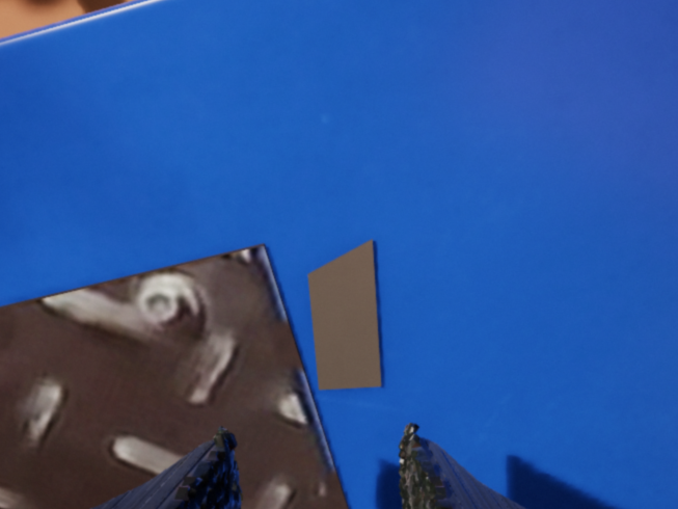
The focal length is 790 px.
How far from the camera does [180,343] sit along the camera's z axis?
0.642 ft

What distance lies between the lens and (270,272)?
0.617 ft

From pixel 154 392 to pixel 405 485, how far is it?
0.080 metres

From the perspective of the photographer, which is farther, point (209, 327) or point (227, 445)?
point (209, 327)

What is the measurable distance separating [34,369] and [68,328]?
0.050 ft

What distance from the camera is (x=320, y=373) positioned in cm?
19.8

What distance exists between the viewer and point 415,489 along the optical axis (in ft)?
0.433

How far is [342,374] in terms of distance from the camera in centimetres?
19.8

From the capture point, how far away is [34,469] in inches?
8.29

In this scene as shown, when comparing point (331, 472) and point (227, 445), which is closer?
point (227, 445)

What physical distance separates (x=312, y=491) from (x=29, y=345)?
0.083 metres

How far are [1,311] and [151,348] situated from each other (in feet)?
0.122

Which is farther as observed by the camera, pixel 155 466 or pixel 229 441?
pixel 155 466

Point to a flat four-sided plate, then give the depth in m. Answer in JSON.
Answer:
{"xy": [346, 358], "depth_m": 0.197}

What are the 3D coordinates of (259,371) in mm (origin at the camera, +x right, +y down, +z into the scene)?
(-20, 29, 198)

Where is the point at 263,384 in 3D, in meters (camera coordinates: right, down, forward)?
(-0.019, 0.033, 0.200)

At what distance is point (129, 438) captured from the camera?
206 mm

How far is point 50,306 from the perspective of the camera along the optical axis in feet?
0.632
